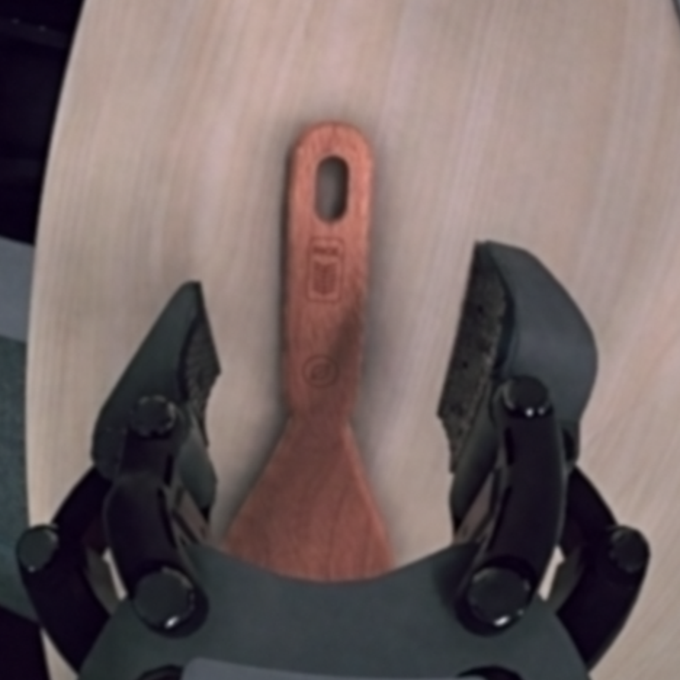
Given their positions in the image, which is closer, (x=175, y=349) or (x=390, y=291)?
(x=175, y=349)

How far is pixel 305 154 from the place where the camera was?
139 millimetres

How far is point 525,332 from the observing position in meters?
0.083

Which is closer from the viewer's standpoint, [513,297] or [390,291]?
[513,297]

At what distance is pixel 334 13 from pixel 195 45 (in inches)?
1.84

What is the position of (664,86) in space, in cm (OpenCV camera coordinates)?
(12.3, -8.6, 14.2)

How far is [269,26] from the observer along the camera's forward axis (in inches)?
5.32

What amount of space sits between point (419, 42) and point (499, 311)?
10.1cm

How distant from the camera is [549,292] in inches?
3.37

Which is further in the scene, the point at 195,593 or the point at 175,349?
the point at 175,349

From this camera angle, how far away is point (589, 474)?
0.193 m

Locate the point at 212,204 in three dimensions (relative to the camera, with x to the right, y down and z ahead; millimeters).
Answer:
(-41, -43, 154)

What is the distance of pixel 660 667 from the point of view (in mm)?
259

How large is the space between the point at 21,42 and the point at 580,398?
555mm

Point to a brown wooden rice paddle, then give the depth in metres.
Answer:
(320, 532), 0.187 metres

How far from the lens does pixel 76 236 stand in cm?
15.6

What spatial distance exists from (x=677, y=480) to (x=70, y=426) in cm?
27.0

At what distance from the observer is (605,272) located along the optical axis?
0.539ft
